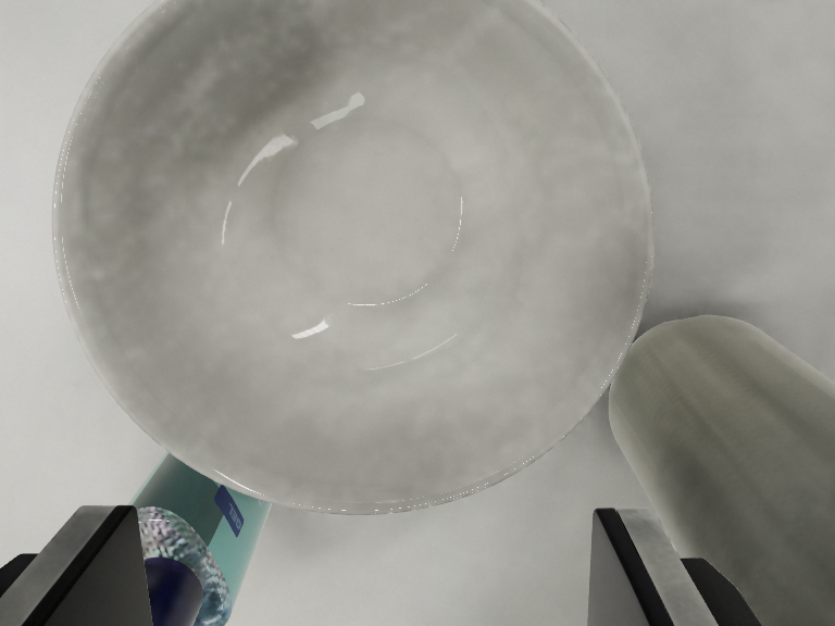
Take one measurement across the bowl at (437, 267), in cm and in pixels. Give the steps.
Real size ≈ 15.5 cm
Edge pixels: (54, 257), (653, 257)
Size in pixels = 653 − 54 = 599 px
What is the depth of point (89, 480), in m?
0.29
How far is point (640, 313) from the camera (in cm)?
18.0
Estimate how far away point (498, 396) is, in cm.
22.1
